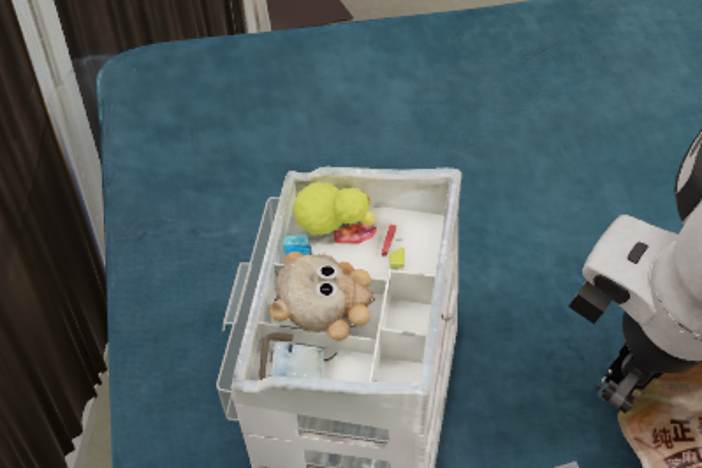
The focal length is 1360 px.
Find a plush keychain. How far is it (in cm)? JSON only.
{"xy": [303, 298], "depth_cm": 107.4}
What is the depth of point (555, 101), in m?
1.499
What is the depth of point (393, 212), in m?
1.189
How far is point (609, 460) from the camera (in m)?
1.233
